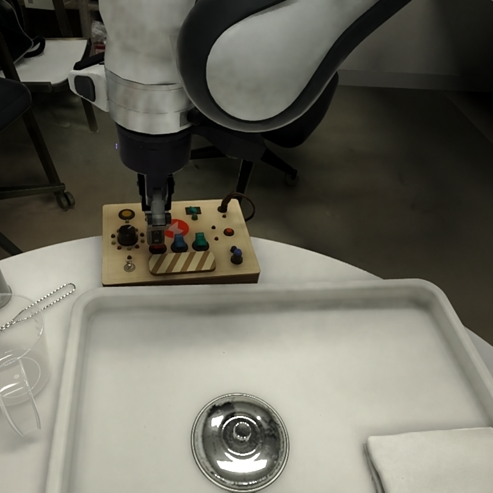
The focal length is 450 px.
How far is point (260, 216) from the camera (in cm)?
182.8
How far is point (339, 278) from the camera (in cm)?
60.0
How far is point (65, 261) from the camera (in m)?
0.579
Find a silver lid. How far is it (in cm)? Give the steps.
Pixel: (233, 440)
Endpoints: (190, 442), (289, 442)
Apparent size = 289 − 190 = 99 px
Actual size ≈ 9.4 cm
Depth = focal length × actual size / apparent size = 450 × 9.4 / 99 = 42.7 cm
